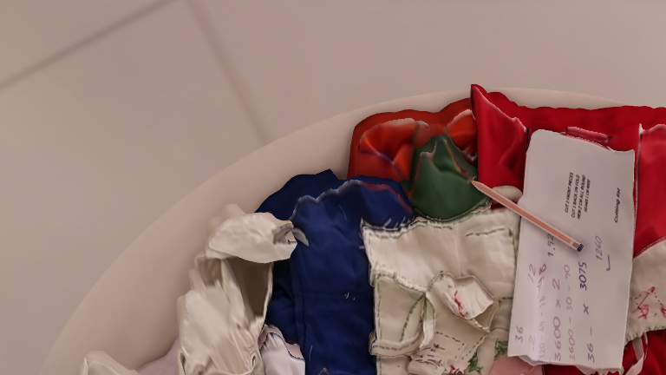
* **pixel (65,209) z-depth:** 7.6 feet
* **sensor-to-orange cloth at (378,156) distance:** 5.2 feet
* **camera range to the white paper sheet at (588,193):** 5.1 feet
* **more distant of pixel (463,53) / the dark green cloth at (432,163):** pixel (463,53)
* **the cream stitched cloth at (448,338) depth estimate:** 5.1 feet
* **depth to pixel (220,260):** 5.0 feet
* **farther item, pixel (479,274) vs pixel (270,125):** pixel (270,125)
